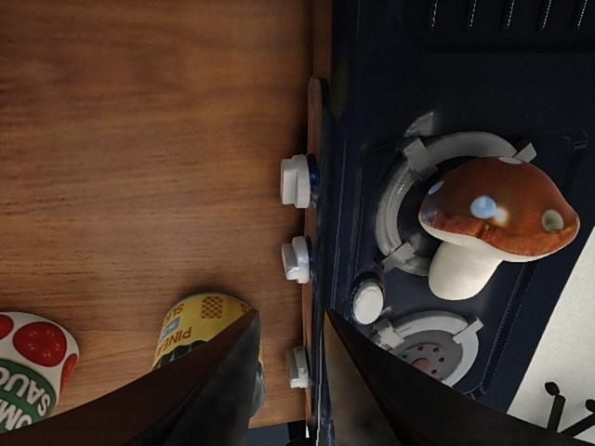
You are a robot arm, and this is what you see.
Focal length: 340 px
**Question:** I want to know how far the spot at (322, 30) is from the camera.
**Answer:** approximately 14.6 centimeters

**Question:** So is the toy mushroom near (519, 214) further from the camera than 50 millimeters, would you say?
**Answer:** yes

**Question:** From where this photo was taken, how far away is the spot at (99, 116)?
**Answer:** approximately 16.7 centimeters

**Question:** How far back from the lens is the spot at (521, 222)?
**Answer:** approximately 11.8 centimeters

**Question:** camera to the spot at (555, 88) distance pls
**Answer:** approximately 14.8 centimeters

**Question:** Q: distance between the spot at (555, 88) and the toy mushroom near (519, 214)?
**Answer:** approximately 7.2 centimeters

